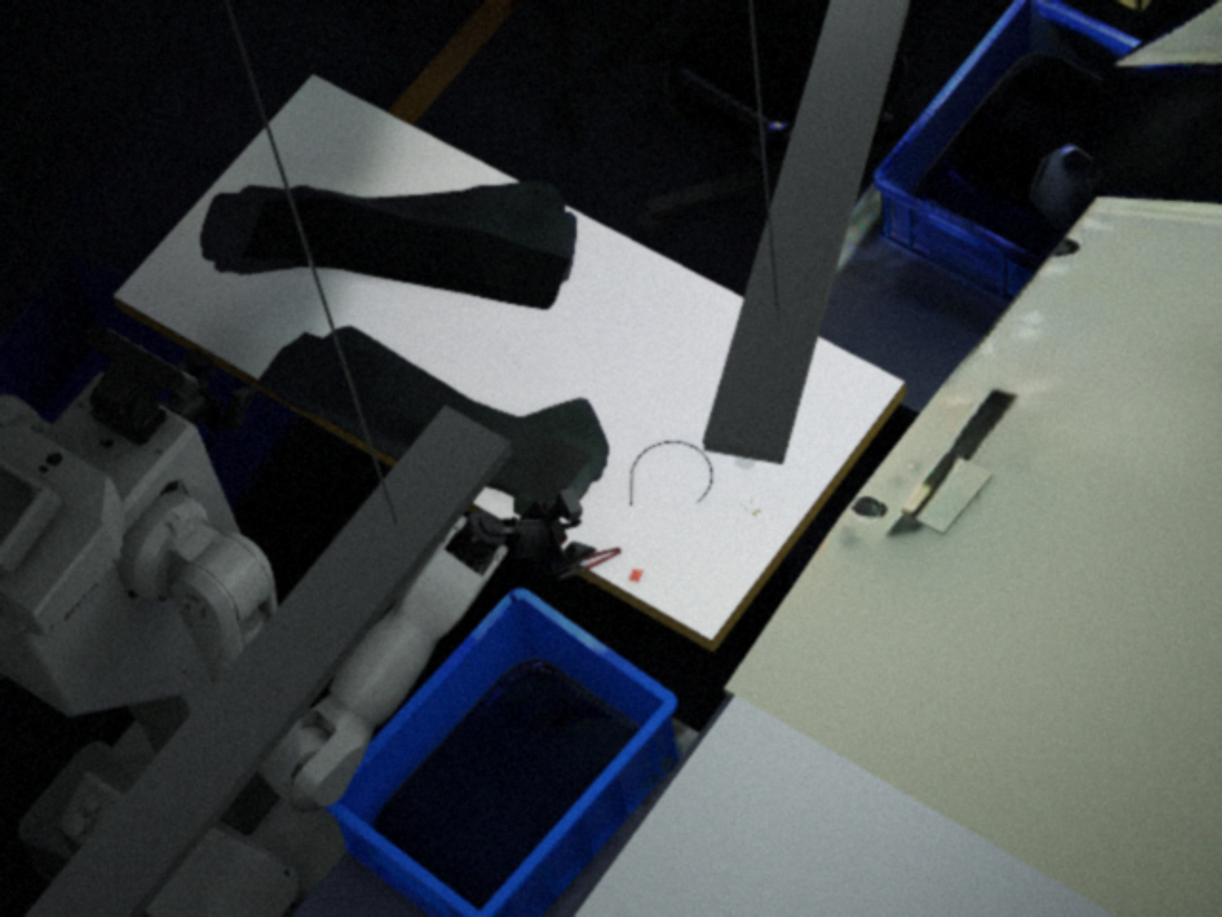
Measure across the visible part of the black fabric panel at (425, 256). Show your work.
Real size ≈ 11.0 cm
Edges: (420, 284), (433, 223)
Size in the image = √((433 - 420)² + (284 - 223)²) = 62 px
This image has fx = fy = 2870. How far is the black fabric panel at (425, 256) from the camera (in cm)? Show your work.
Depth = focal length · real size / size in the image = 2870 · 11.0 / 62 = 509.2 cm
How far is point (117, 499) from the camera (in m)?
3.962
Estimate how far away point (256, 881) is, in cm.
471.4
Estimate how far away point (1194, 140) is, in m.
4.867
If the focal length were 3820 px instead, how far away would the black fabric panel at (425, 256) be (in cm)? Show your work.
Depth = focal length · real size / size in the image = 3820 · 11.0 / 62 = 677.7 cm
